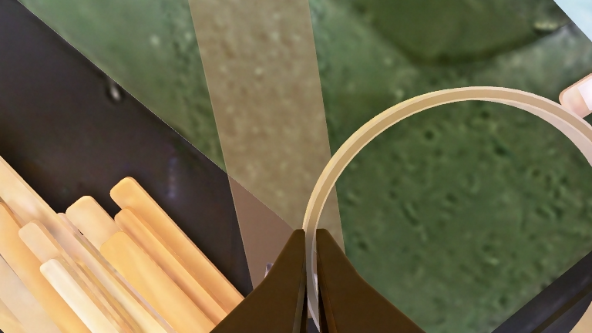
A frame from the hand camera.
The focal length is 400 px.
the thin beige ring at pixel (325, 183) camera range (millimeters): 109
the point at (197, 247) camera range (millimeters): 151
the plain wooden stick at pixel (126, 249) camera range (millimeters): 147
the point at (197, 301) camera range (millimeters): 152
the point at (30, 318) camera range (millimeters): 148
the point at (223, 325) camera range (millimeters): 64
